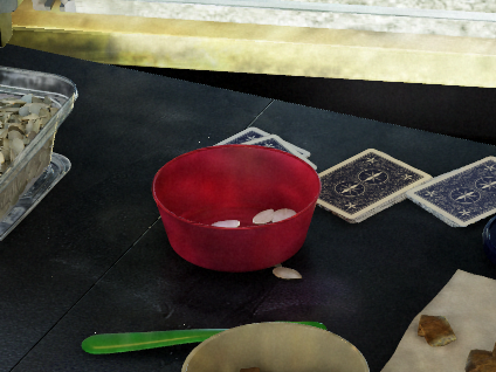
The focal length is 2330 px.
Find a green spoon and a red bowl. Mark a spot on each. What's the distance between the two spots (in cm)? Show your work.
Green spoon: at (136, 341), depth ≈ 153.4 cm
Red bowl: at (233, 190), depth ≈ 169.2 cm
Offset in the image plane ≈ 11.8 cm
Depth offset = 169.2 − 153.4 = 15.8 cm
Total distance = √(offset in the image plane² + depth offset²) = √(11.8² + 15.8²) = 19.7 cm
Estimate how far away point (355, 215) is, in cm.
167.7
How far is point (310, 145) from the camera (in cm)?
177.7
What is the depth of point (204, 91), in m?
1.852
